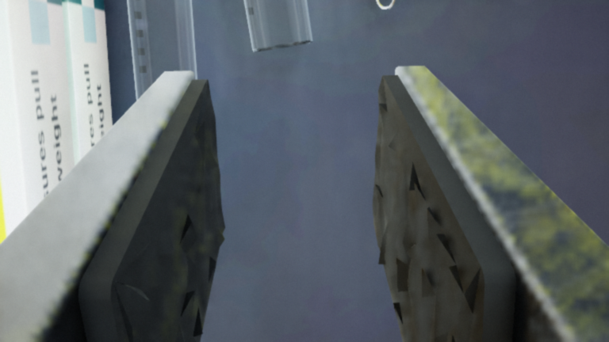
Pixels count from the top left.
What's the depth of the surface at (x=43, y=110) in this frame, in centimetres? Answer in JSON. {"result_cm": 13.4}
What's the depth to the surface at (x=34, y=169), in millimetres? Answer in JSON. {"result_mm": 130}
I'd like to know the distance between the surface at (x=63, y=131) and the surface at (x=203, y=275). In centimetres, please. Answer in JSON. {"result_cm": 10.2}
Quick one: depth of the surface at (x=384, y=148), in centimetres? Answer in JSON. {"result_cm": 6.8}
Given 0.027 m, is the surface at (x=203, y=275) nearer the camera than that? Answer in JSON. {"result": false}
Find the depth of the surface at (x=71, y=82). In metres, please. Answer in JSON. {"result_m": 0.149}
